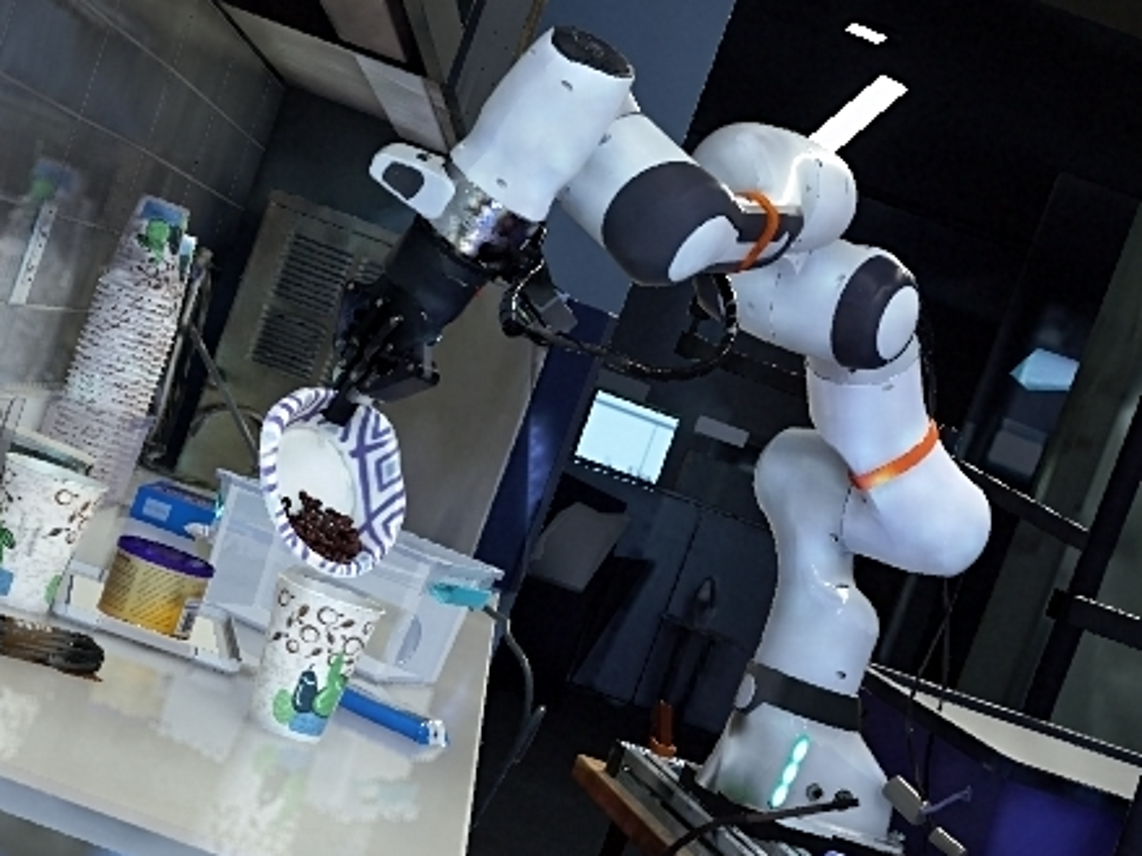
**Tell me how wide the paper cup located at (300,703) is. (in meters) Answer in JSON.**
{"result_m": 0.07}

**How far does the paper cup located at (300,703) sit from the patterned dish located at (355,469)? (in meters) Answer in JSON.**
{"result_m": 0.21}

